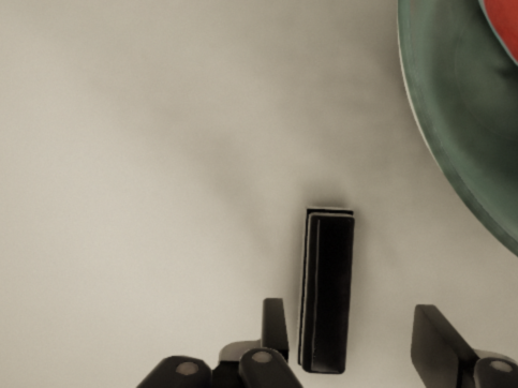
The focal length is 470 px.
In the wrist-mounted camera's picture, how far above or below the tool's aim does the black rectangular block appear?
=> up: 0.014m
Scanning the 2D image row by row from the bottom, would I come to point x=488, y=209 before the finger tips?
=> no
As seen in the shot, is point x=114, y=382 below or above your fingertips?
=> below
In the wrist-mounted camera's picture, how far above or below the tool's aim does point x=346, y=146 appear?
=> up: 0.057m
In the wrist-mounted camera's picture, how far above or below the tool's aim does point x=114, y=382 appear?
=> down: 0.048m
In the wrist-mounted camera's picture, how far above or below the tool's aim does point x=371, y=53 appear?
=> up: 0.097m
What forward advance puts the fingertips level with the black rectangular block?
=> 0.025m
